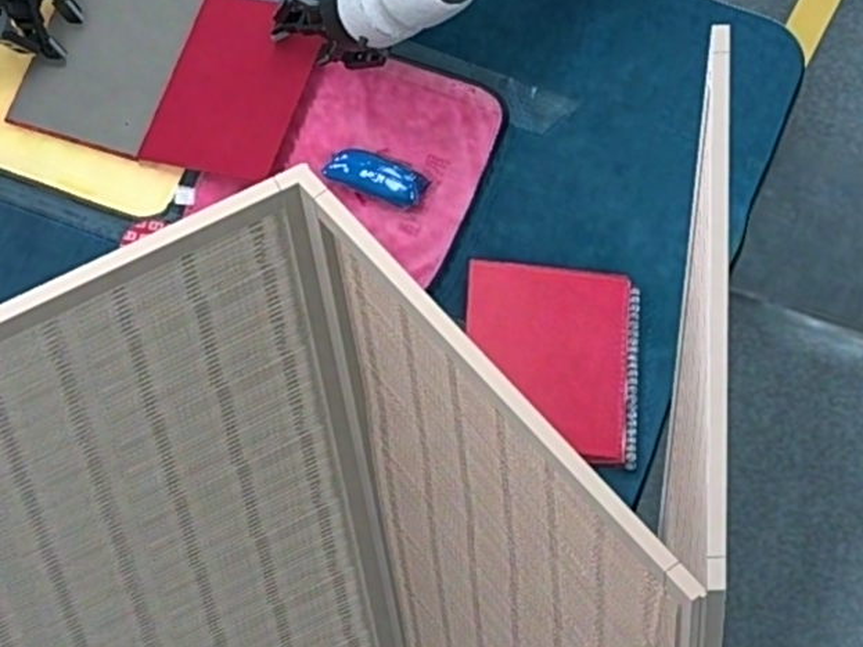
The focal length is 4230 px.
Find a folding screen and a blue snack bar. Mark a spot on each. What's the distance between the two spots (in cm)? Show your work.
Folding screen: pixel (435, 629), depth ≈ 431.5 cm
Blue snack bar: pixel (383, 180), depth ≈ 457.1 cm
Offset across the image ≈ 47.7 cm
Depth offset = 457.1 - 431.5 = 25.6 cm
Straight-line distance = √(offset across the image² + depth offset²) = √(47.7² + 25.6²) = 54.1 cm
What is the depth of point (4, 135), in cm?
464.3
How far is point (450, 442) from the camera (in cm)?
373.8
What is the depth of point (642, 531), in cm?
340.4
